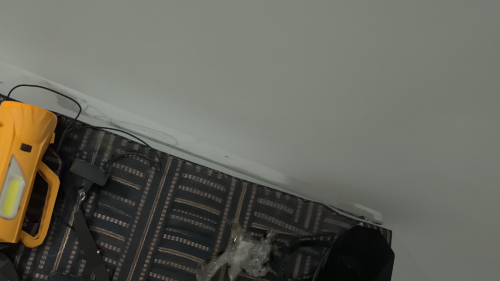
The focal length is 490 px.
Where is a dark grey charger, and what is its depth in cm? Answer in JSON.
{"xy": [77, 167], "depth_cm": 86.7}
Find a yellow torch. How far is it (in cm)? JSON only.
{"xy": [25, 143], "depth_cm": 80.3}
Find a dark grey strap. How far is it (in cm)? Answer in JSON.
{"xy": [86, 246], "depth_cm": 87.1}
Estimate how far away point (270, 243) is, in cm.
94.7
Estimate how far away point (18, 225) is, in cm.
79.7
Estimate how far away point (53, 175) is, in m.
0.836
